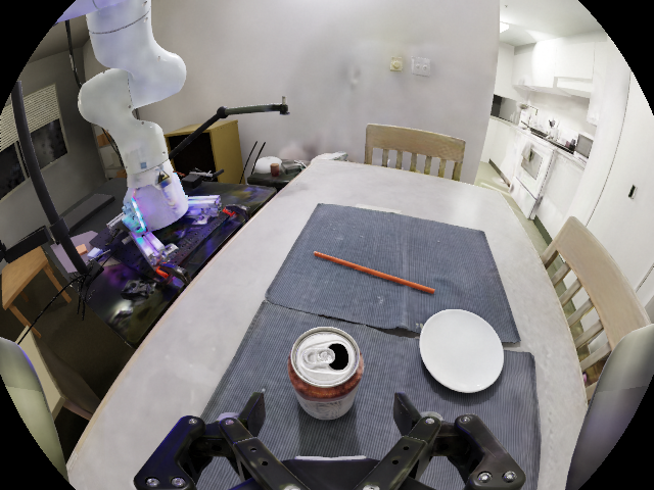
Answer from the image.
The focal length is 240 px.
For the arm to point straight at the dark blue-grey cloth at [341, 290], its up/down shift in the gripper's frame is 5.8 cm up.
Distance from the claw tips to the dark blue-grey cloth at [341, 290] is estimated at 24.5 cm.
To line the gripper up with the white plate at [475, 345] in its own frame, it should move 21.8 cm right and 2.6 cm down.
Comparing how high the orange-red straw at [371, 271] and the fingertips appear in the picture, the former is higher.
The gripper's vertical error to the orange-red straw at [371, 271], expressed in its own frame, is 9.0 cm up.
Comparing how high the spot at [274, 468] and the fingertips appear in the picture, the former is lower.
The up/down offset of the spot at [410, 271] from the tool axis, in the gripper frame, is 8.8 cm up.
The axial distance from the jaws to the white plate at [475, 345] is 14.7 cm.
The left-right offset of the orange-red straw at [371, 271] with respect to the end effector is 7.6 cm right.
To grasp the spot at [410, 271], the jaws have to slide right.
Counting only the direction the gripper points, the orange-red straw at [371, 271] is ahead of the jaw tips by 25.9 cm.
